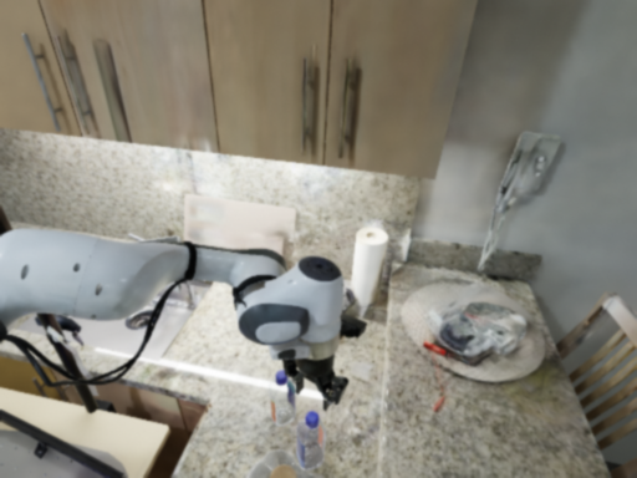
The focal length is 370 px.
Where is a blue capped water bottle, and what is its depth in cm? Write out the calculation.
Position in the image: (281, 397)
Edges: (270, 402), (295, 402)
Size in the image = 295 - 270 = 25 px
Real size ≈ 6.5 cm
Distance from the camera = focal length · real size / size in the image = 370 · 6.5 / 25 = 96.2 cm
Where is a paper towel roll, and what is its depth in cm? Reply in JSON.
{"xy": [370, 254], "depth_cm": 122.8}
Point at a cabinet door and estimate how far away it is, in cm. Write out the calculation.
Position in the image: (408, 110)
Edges: (328, 82), (456, 89)
Size in the image = √((456 - 328)² + (89 - 82)²) = 128 px
Real size ≈ 27.7 cm
Distance from the camera = focal length · real size / size in the image = 370 · 27.7 / 128 = 80.1 cm
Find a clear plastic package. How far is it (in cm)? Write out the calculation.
Position in the image: (493, 325)
Edges: (436, 332), (526, 325)
Size in the image = √((526 - 436)² + (332 - 325)²) = 90 px
Real size ≈ 28.0 cm
Distance from the camera = focal length · real size / size in the image = 370 · 28.0 / 90 = 115.1 cm
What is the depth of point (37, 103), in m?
1.022
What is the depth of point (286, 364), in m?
0.746
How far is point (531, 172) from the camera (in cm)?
111.6
